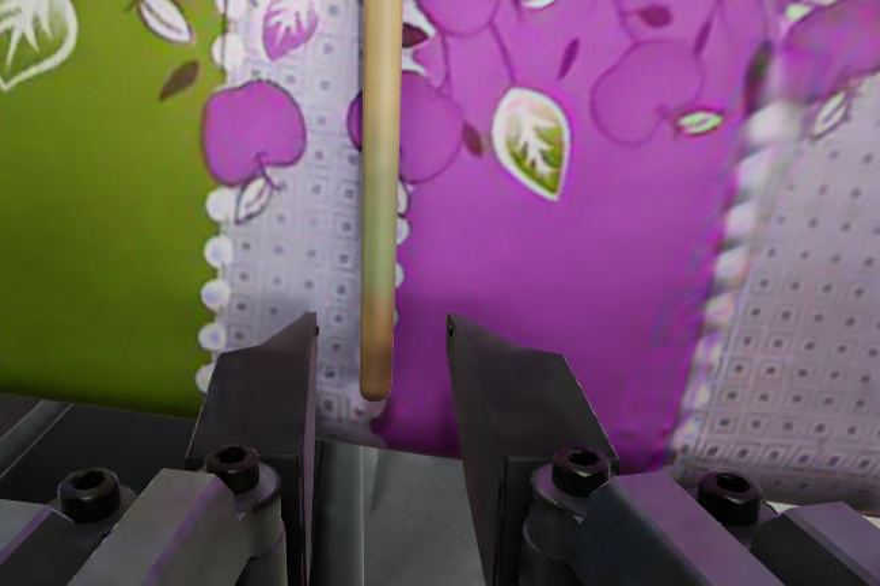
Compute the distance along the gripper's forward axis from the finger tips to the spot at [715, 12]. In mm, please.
roughly 10 millimeters
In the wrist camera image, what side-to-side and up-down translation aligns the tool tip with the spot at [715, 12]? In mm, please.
right by 56 millimeters, up by 55 millimeters
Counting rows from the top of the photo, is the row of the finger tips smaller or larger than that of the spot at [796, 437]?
smaller
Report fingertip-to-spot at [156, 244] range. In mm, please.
roughly 46 millimeters
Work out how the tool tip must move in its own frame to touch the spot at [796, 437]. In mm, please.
right by 84 millimeters, down by 27 millimeters, forward by 10 millimeters
